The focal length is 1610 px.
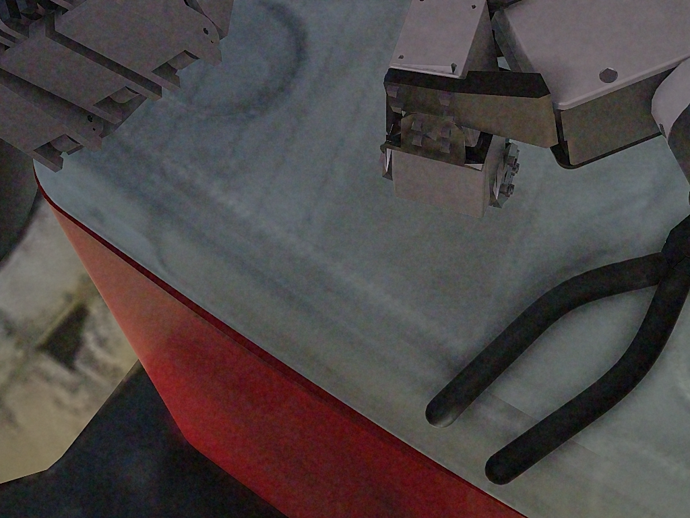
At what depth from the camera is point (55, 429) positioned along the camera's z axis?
1.76 meters

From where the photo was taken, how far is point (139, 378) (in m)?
1.08

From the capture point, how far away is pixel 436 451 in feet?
2.25

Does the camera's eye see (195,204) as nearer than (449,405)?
No

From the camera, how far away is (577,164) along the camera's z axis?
0.51 m

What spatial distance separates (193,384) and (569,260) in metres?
0.28

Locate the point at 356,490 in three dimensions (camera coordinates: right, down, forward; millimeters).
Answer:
(6, 118, 828)

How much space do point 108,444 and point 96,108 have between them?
475 millimetres

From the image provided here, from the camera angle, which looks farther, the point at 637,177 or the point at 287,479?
the point at 287,479

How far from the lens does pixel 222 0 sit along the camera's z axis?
0.63m

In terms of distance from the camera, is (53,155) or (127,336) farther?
(127,336)

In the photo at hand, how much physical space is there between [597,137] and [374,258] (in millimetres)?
199

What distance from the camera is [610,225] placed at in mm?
680

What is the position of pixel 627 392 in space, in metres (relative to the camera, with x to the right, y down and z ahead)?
(0.111, 0.053, 0.634)

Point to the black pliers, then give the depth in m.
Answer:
(677,259), 0.657 m

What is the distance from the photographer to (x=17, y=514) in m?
1.06

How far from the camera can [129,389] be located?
1082 millimetres

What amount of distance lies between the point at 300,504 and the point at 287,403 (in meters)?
0.21
